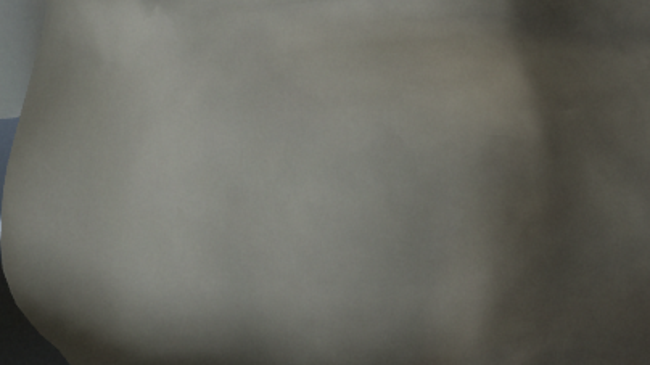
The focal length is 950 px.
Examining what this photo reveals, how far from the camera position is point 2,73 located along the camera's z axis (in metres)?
0.215

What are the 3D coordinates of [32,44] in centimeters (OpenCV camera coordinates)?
(-6.4, -3.1, 21.9)

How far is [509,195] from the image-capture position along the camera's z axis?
0.206ft

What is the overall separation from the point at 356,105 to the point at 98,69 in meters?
0.021

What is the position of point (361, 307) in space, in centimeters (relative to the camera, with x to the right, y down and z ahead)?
(0.3, 0.9, 6.6)

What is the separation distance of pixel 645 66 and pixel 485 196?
1.9cm

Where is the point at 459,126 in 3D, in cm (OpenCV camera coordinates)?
(0.9, -0.4, 6.2)

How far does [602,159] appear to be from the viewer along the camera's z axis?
0.065 m

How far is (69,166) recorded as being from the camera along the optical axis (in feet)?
0.236

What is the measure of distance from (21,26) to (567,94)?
17.0 centimetres

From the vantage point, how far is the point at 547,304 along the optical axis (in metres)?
0.069

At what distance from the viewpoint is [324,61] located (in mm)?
65

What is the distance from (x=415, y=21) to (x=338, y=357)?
0.025 meters

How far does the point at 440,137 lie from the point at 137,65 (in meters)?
0.023

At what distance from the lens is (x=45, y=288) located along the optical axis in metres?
0.078

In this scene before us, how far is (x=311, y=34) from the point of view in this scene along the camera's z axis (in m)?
0.066

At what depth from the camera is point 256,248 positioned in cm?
6.5
